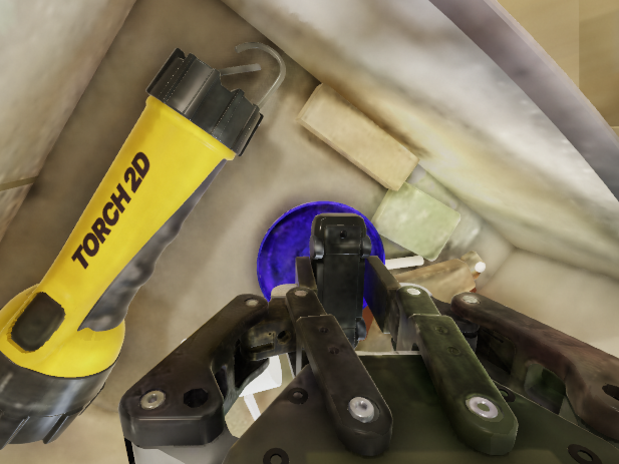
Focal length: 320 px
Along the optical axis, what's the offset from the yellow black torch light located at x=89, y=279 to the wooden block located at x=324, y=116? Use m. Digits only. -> 0.045
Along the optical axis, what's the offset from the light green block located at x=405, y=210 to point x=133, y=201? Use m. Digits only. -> -0.084
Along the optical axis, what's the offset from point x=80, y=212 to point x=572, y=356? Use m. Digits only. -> -0.081
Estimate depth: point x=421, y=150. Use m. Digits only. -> 0.207
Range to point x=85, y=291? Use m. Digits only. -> 0.140
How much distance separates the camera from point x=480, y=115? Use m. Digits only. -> 0.147
